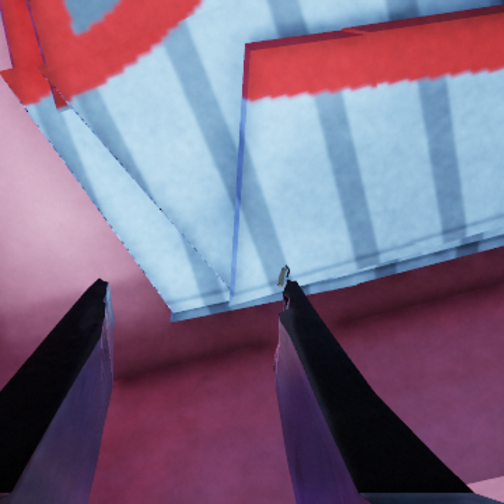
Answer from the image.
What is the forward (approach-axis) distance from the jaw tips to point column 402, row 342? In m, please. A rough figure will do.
approx. 0.07 m
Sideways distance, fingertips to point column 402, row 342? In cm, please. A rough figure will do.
right: 7 cm
